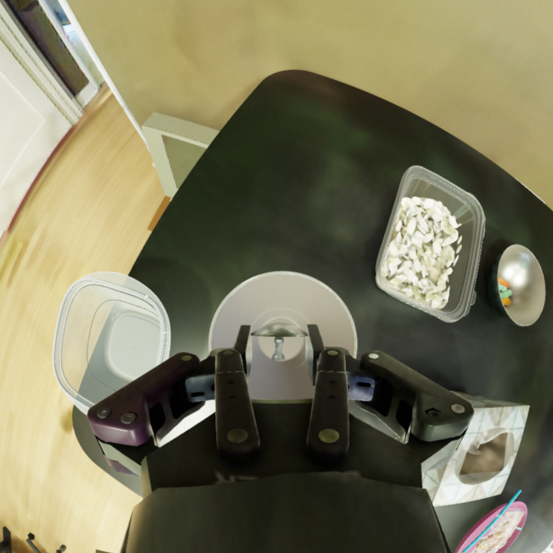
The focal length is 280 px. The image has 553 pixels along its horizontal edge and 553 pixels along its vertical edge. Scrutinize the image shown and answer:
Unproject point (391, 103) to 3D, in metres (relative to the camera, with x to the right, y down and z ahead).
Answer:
(0.220, -0.328, 0.425)

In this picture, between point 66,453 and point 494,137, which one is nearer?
point 494,137

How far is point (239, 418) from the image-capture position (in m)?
0.075

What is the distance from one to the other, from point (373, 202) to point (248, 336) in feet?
1.031

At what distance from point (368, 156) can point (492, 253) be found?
0.266 metres

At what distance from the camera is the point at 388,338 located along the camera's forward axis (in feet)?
1.119

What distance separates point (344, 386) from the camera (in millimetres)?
91

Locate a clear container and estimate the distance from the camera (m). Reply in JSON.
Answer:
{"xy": [466, 216], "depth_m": 0.331}

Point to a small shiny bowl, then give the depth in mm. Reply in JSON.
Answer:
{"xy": [524, 307], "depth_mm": 321}

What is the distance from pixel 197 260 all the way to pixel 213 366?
26.3cm

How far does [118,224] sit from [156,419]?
1310 millimetres

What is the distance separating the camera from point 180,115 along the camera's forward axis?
0.799 m

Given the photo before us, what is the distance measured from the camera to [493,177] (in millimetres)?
395

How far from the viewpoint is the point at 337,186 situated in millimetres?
386

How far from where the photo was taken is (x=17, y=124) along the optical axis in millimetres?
927

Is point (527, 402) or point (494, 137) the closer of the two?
point (527, 402)

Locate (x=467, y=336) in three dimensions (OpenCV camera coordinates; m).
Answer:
(0.284, 0.091, 0.339)

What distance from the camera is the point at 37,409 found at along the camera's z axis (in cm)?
96.8
